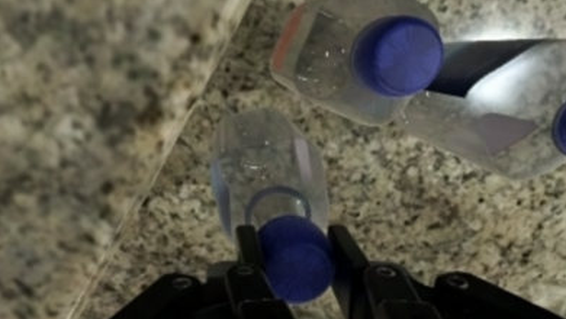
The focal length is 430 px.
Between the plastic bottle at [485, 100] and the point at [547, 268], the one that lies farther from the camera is the point at [547, 268].
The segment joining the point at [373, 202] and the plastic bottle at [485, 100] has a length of 16.7 cm.
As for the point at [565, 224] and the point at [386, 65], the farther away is the point at [565, 224].
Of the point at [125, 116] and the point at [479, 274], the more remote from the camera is the point at [479, 274].
